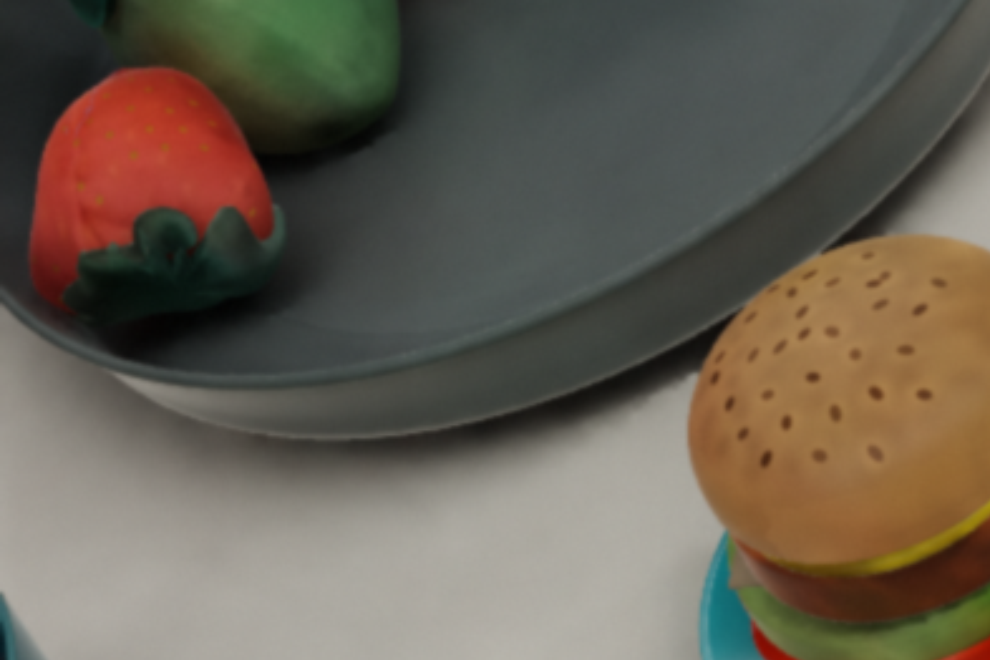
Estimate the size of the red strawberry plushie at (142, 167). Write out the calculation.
Real size ≈ 5.0 cm
Opposite edges: (125, 68), (169, 312)
Size in pixels = √((169 - 125)² + (312 - 68)²) = 248 px
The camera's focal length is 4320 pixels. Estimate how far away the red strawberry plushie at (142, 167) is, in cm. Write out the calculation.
Depth = focal length × real size / size in pixels = 4320 × 5.0 / 248 = 87.1 cm
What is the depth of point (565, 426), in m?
0.83
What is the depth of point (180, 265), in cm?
85.5
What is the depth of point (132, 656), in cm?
83.4
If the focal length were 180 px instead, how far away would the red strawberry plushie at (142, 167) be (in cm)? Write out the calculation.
Depth = focal length × real size / size in pixels = 180 × 5.0 / 248 = 3.6 cm
